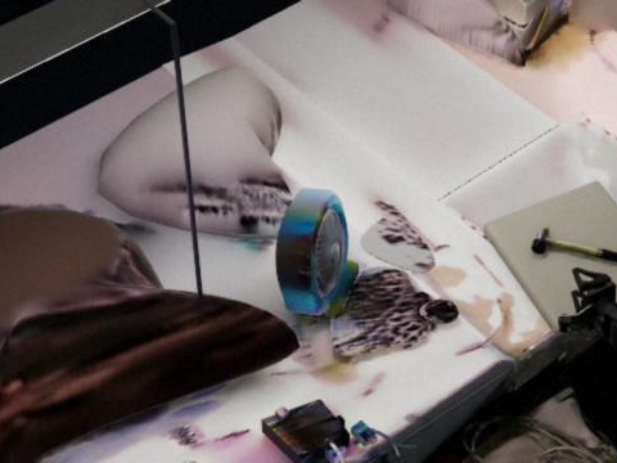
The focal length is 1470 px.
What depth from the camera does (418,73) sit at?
12.886ft

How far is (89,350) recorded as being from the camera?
2.994 m

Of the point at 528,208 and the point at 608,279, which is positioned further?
the point at 528,208

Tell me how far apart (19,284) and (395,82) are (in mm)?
1317

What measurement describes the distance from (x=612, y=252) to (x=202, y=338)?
3.270 feet

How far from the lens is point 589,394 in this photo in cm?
402.6

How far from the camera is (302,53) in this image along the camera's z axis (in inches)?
157.33

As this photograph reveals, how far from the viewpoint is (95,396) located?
3042mm

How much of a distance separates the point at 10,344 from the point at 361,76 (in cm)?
138.6

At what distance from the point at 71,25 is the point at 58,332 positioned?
0.734 m

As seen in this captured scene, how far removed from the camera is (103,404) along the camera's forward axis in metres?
3.060

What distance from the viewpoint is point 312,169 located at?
366.6 centimetres

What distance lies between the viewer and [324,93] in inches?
152.85

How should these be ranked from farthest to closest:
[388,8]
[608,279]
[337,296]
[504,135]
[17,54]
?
[388,8], [504,135], [337,296], [608,279], [17,54]

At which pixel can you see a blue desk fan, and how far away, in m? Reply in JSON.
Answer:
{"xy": [314, 286], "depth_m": 3.199}

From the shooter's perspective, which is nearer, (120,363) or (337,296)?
(120,363)

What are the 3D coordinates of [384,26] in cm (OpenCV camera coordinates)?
(21.1, -56.6, 406.8)

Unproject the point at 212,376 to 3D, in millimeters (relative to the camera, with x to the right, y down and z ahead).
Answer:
(-202, 305, 3113)
